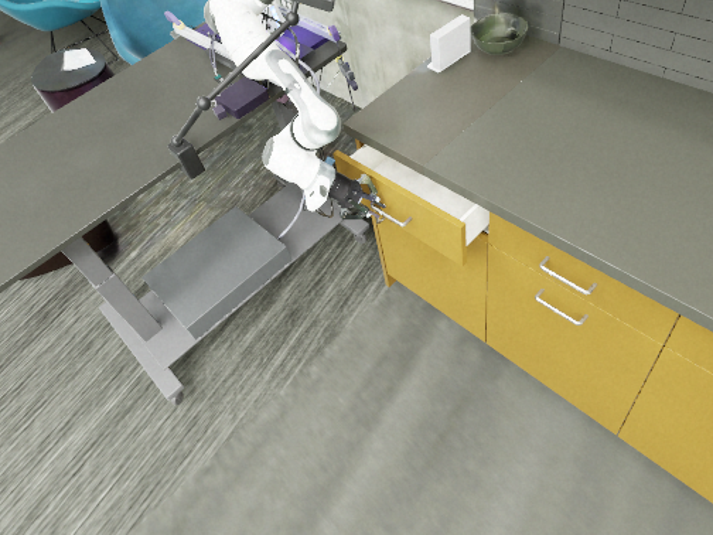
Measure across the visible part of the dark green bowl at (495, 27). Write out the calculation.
Physical span ≈ 16.5 cm
Edge pixels: (472, 33), (525, 33)
Span in the image = 525 - 472 = 53 px
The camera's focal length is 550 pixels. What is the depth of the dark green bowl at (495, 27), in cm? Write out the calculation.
Distance = focal length · physical span / span in the image = 550 · 16.5 / 53 = 171.2 cm
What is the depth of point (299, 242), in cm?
226.8
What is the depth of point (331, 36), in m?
1.693
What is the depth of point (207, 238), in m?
2.259
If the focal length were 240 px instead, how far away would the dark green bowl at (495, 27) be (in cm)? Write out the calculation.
Distance = focal length · physical span / span in the image = 240 · 16.5 / 53 = 74.7 cm
